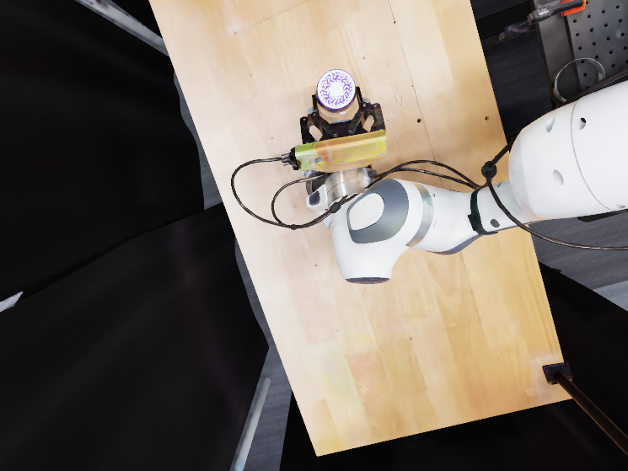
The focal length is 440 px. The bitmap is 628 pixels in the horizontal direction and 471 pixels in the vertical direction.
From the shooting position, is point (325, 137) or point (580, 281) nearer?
point (325, 137)

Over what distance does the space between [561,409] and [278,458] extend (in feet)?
4.566

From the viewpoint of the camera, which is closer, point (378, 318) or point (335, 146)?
point (335, 146)

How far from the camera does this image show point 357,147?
2.140 ft

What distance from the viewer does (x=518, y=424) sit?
3.457ft

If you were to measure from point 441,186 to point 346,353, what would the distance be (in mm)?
423

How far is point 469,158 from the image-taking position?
0.931 metres

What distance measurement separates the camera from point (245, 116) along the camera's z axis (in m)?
0.930

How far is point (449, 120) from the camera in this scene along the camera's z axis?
36.17 inches

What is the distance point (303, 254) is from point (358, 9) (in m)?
0.508

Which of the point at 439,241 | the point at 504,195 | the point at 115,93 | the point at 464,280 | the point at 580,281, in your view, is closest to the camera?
the point at 504,195

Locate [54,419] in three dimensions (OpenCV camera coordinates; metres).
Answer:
(-0.377, 0.267, 0.615)

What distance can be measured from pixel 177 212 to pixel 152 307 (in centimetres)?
57.2

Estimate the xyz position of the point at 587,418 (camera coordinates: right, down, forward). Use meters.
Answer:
(0.588, 0.395, 0.999)

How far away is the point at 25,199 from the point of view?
743 millimetres

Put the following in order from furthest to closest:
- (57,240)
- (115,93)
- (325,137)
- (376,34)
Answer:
(115,93) > (376,34) > (57,240) > (325,137)

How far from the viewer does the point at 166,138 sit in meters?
1.469

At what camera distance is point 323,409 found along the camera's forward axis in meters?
1.047

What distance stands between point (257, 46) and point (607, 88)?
26.51 inches

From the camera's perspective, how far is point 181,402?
1.055 meters

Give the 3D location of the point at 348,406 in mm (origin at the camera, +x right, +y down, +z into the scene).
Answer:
(79, 401, 1043)

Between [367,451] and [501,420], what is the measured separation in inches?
12.89

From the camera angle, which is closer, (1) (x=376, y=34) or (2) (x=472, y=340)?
(1) (x=376, y=34)
